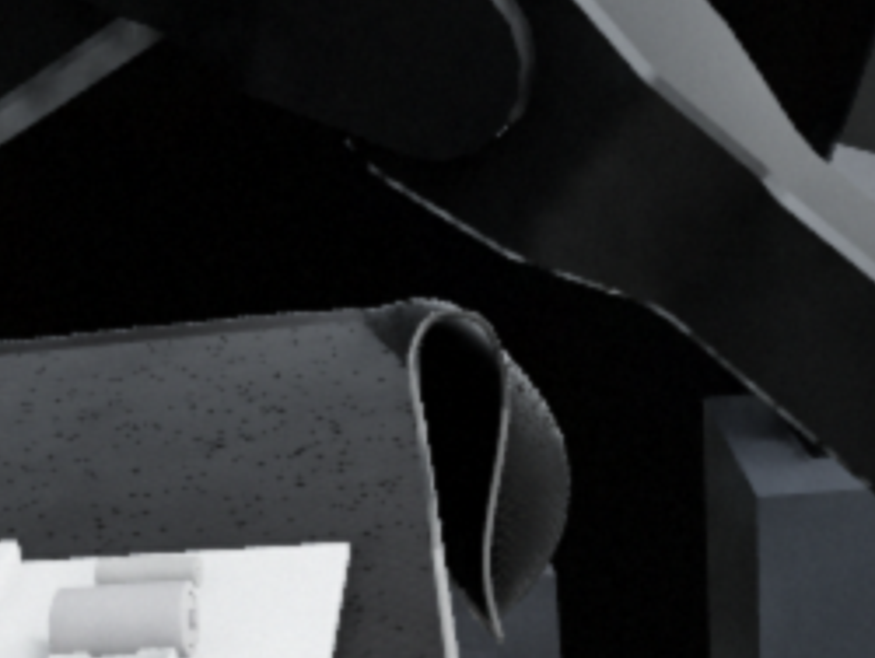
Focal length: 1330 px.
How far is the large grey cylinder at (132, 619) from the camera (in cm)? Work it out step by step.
Actual span ~ 6.3 cm
Edge pixels: (49, 619), (198, 619)
Span in the image = 198 - 49 = 149 px
Depth = focal length * actual span / span in the image = 1330 * 6.3 / 149 = 56.2 cm
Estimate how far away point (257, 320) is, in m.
1.051
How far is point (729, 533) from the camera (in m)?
0.769
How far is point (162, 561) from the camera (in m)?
0.632
